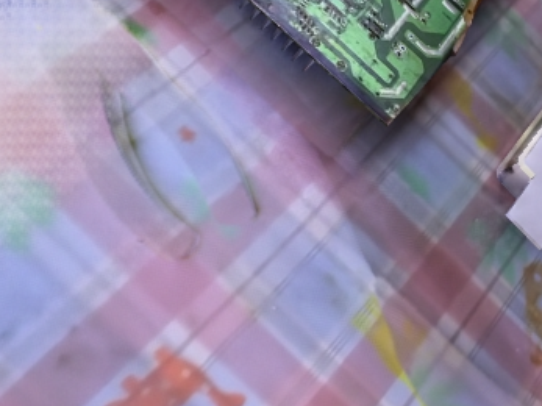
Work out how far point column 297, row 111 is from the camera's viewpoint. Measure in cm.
about 39.3 cm
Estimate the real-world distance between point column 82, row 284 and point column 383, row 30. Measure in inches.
about 7.9 in
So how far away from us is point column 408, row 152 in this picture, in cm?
about 41.4 cm
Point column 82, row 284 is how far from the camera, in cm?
about 30.7 cm
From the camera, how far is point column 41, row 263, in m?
about 0.304 m
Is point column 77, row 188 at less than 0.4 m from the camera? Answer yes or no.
yes
